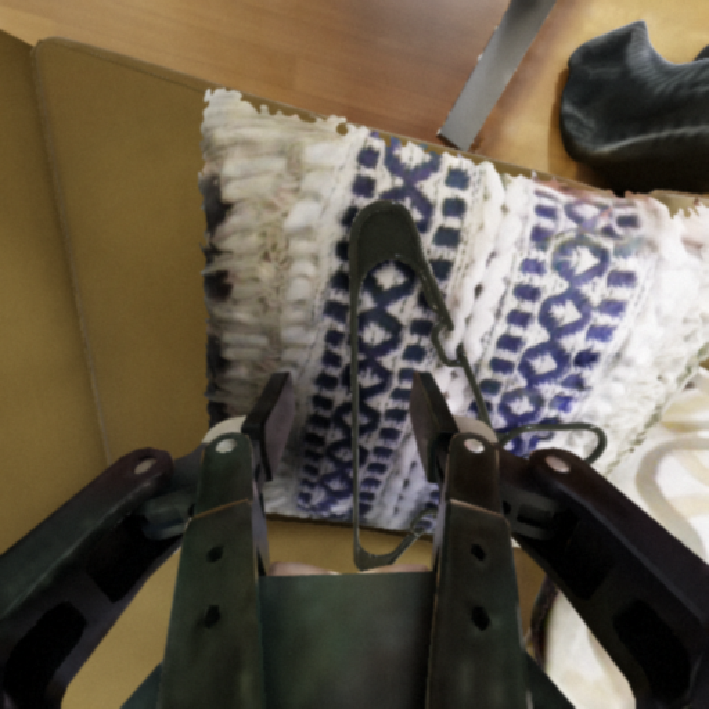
Report the depth value at the dark clothes hanger near [392, 222].
(a) 7.3 inches (b) 14.1 inches
=> (a) 7.3 inches
What depth does the camera see the surface at [644, 24] at?
(a) 20.9 inches (b) 14.8 inches
=> (a) 20.9 inches
Tell me the distance from the viewpoint to the surface at [123, 590].
(a) 1.6 inches (b) 2.5 inches
=> (b) 2.5 inches
Give me the range from the camera to the surface at [526, 472].
(a) 0.8 inches (b) 1.5 inches (c) 2.9 inches (d) 0.4 inches
=> (c) 2.9 inches
For this photo, is the surface at [406, 427] or the surface at [571, 58] closer to the camera?
(a) the surface at [406, 427] (b) the surface at [571, 58]
=> (a) the surface at [406, 427]
Tell me how far into the scene the surface at [496, 128] sits, measured from the camera.
(a) 37.7 inches (b) 25.7 inches (c) 55.4 inches
=> (b) 25.7 inches
